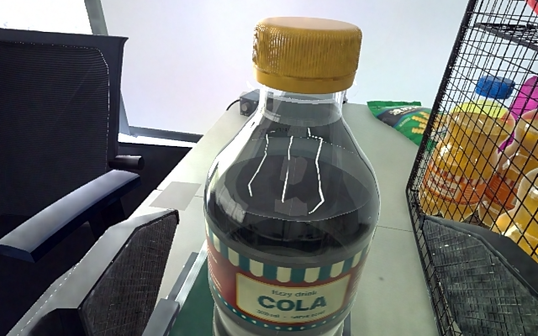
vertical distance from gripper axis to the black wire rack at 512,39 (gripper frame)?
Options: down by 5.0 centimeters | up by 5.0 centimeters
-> up by 5.0 centimeters
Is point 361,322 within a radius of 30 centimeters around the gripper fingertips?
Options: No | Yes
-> Yes
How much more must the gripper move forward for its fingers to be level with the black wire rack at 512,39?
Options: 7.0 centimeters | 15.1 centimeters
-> 15.1 centimeters
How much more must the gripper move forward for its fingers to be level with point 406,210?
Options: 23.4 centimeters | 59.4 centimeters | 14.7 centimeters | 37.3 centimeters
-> 23.4 centimeters
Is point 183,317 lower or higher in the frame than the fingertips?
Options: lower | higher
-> lower
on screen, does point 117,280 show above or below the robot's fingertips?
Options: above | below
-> below
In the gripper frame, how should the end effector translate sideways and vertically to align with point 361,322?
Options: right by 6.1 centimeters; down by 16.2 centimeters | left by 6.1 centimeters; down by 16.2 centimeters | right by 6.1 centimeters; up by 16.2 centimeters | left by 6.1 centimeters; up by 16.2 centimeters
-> right by 6.1 centimeters; down by 16.2 centimeters
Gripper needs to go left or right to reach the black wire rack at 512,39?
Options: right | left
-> right
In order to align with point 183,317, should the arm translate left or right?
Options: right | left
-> left
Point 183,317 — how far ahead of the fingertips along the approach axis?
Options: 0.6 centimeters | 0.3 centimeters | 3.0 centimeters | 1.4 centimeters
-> 3.0 centimeters
